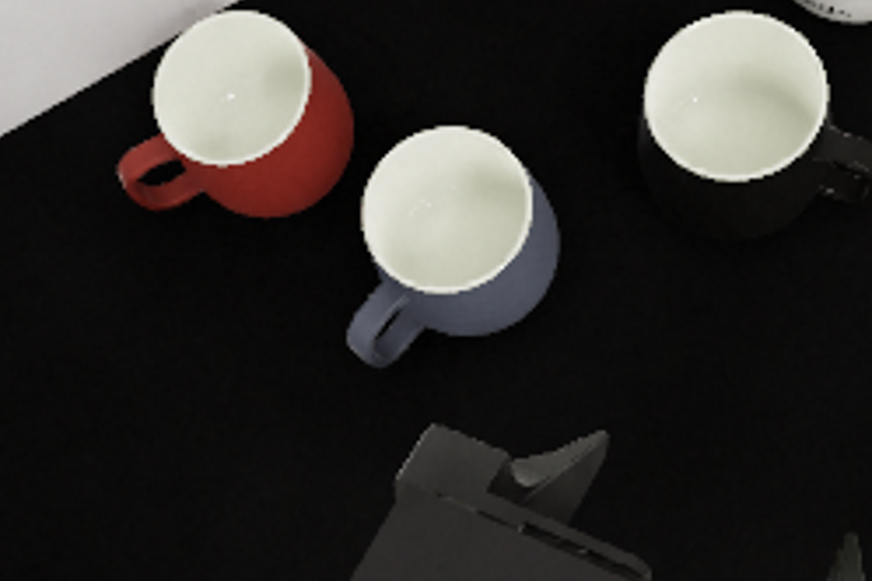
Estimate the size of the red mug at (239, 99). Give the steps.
Physical size ≈ 10.2 cm
Edges: (232, 209), (246, 10)
Apparent size = √((246 − 232)² + (209 − 10)²) = 199 px
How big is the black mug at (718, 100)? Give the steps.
Physical size ≈ 10.9 cm
Edges: (674, 35), (795, 216)
Apparent size = √((795 − 674)² + (216 − 35)²) = 218 px
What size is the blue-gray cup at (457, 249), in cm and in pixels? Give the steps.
Physical size ≈ 10.2 cm
Edges: (448, 335), (471, 130)
Apparent size = √((471 − 448)² + (335 − 130)²) = 206 px
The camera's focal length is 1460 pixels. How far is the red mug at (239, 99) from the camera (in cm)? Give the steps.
Distance from the camera = focal length × physical size / apparent size = 1460 × 10.2 / 199 = 74.8 cm
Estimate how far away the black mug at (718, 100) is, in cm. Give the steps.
Distance from the camera = focal length × physical size / apparent size = 1460 × 10.9 / 218 = 73.0 cm
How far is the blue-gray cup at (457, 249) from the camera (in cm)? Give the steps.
Distance from the camera = focal length × physical size / apparent size = 1460 × 10.2 / 206 = 72.3 cm
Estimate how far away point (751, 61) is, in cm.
73.1
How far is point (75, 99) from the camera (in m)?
0.84
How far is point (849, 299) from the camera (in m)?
0.73
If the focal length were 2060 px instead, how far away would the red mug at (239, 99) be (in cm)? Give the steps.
Distance from the camera = focal length × physical size / apparent size = 2060 × 10.2 / 199 = 105.6 cm
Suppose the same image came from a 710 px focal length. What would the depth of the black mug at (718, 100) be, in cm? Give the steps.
Distance from the camera = focal length × physical size / apparent size = 710 × 10.9 / 218 = 35.5 cm
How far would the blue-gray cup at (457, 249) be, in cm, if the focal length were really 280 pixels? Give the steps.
Distance from the camera = focal length × physical size / apparent size = 280 × 10.2 / 206 = 13.9 cm
